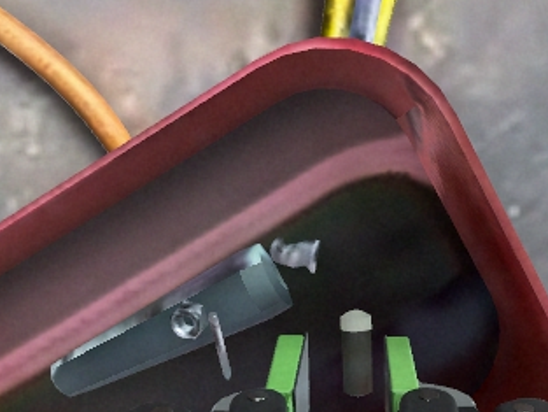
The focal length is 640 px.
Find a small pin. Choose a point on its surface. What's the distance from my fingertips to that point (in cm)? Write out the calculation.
Where the fingertips would meet: at (346, 373), depth ~ 17.9 cm
Small pin: at (359, 383), depth ~ 20.6 cm
Ahead = object depth - fingertip depth = 20.6 - 17.9 = 2.7 cm
Right of the fingertips ~ 0.4 cm
Down from the fingertips ~ 0.8 cm
Distance = sqrt(ahead**2 + right**2 + down**2) = sqrt(2.7**2 + 0.4**2 + 0.8**2) = 2.8 cm
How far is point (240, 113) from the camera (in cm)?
17.8
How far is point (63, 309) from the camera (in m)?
0.20
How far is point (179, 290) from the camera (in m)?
0.20
